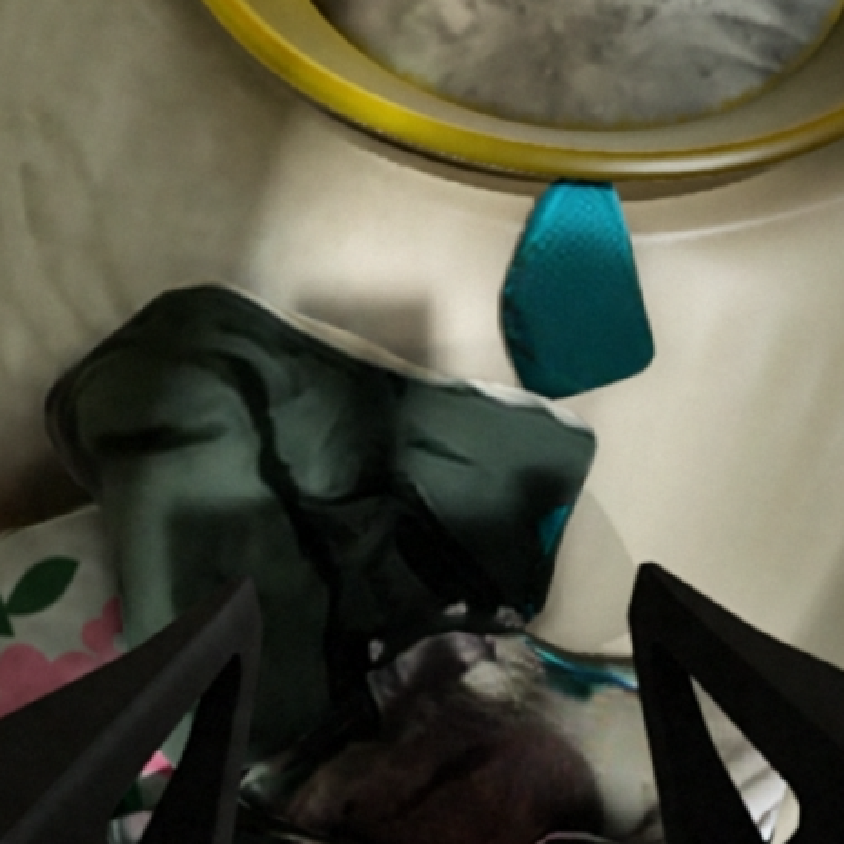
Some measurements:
Is the dark green garment at (374, 530) to the gripper's left or to its right? Return JSON.
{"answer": "left"}
I'm teleoperating. How do I nudge the gripper in its own frame to get to the spot at pixel (423, 703)? Use m. Return JSON. Use signs: + is right and up and forward.
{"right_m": -0.007, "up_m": -0.088, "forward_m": 0.041}
Give the lateral move that would center the gripper on the spot at pixel (538, 320). Use m. Return JSON. Count right as positive.
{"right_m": 0.032}
Work out how far left or right the spot at pixel (149, 422) is from the claw. Use m. Return JSON. Positive means right.
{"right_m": -0.088}
How far forward of the tool tip is the dark green garment at (374, 530), along the tool axis? Use m. Return JSON.
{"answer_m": 0.080}
Moving forward 0.03 m along where it's aimed, does the hand stay short of the spot at pixel (149, 422)? Return JSON.
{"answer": true}
